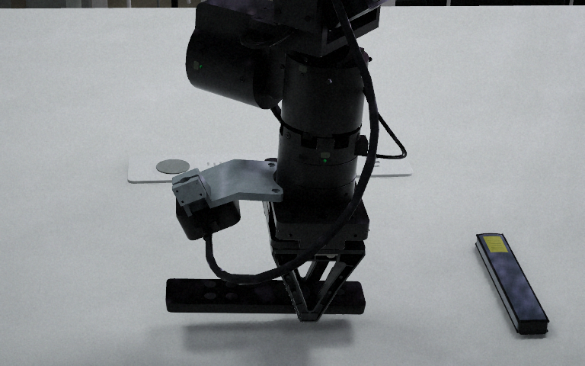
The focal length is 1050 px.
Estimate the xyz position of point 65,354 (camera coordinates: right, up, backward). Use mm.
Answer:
(-166, -126, -767)

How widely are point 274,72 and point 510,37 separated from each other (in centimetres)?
82.6

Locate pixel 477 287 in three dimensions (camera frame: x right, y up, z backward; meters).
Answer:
(0.154, -0.087, -0.866)

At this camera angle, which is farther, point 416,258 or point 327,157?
point 416,258

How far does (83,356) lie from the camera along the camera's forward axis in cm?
76.6

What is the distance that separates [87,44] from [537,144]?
24.36 inches

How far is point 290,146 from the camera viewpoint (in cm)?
72.0

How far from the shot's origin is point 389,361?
76.9 centimetres

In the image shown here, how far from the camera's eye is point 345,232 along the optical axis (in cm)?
71.7

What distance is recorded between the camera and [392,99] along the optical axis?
1.248 m

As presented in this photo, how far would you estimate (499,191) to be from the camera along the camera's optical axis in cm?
103.2

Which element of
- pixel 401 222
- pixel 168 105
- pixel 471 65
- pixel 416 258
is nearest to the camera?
pixel 416 258

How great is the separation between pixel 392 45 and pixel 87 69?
414 mm

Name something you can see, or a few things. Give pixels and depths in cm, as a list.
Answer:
- long dark box (508, 286): 84.6 cm
- round grey button (171, 164): 105.8 cm

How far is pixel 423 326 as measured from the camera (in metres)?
0.812

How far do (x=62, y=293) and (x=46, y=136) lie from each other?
1.057ft

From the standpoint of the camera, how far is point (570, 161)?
1100mm

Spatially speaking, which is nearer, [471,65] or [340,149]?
[340,149]
